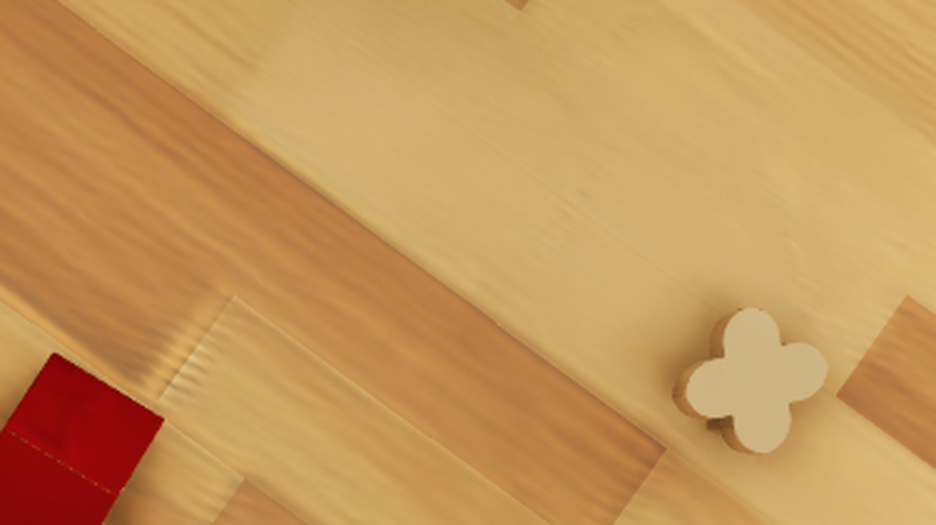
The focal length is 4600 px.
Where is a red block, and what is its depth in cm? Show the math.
Pixel: (100, 429)
Edge pixels: (2, 427), (117, 497)
Span in pixels = √((117 - 2)² + (497 - 427)²) = 135 px
True span ≈ 2.9 cm
Distance from the camera = focal length · true span / span in pixels = 4600 · 2.9 / 135 = 98.8 cm
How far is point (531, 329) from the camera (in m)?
1.031
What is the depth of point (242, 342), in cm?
102.8
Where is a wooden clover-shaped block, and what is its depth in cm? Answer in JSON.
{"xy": [753, 421], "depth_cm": 100.4}
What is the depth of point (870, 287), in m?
1.036
